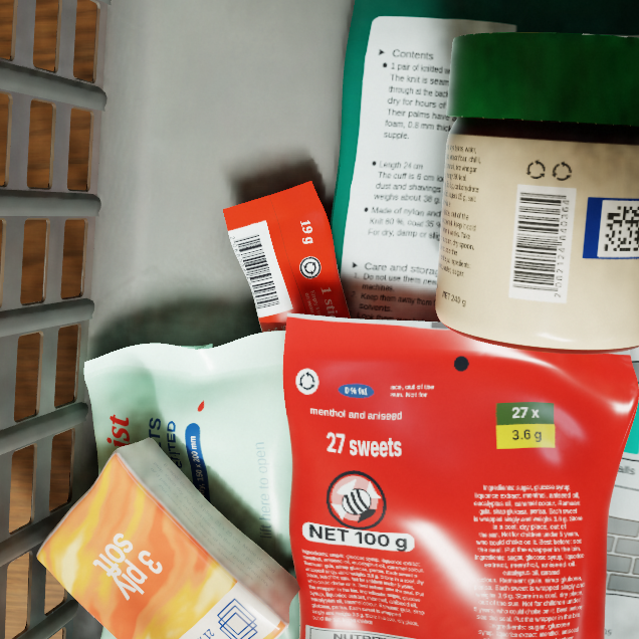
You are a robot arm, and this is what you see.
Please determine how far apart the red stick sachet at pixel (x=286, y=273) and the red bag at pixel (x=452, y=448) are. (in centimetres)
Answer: Roughly 7.9cm in a straight line.
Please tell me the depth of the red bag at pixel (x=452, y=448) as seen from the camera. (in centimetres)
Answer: Roughly 30.0cm from the viewpoint.
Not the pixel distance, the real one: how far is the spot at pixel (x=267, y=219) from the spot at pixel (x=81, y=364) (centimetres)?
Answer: 8.3cm or so.
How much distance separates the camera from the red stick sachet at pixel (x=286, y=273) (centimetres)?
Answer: Roughly 32.3cm.
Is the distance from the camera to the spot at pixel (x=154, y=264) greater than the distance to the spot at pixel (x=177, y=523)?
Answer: Yes
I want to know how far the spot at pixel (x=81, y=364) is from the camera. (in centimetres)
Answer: Somewhere near 34.2cm.
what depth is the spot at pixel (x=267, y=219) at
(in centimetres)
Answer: 32.3cm, roughly.
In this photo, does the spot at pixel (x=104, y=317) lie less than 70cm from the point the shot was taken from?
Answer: Yes
